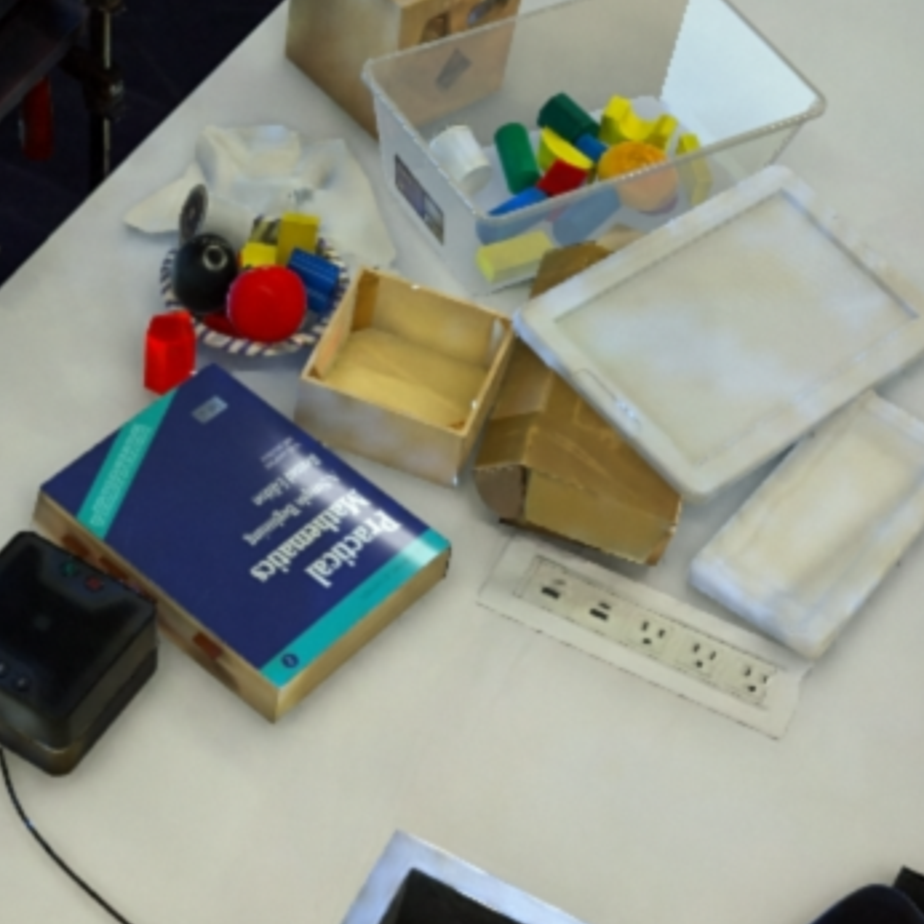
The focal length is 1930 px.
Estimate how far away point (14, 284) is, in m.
1.559
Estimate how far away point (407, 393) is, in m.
1.509
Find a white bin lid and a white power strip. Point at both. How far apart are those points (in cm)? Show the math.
White bin lid: pixel (666, 316), depth ≈ 149.9 cm
White power strip: pixel (639, 647), depth ≈ 138.6 cm
Offset in the image plane ≈ 26.1 cm
Depth offset = 149.9 - 138.6 = 11.3 cm
Total distance = √(offset in the image plane² + depth offset²) = √(26.1² + 11.3²) = 28.4 cm
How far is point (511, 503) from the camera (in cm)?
140.1
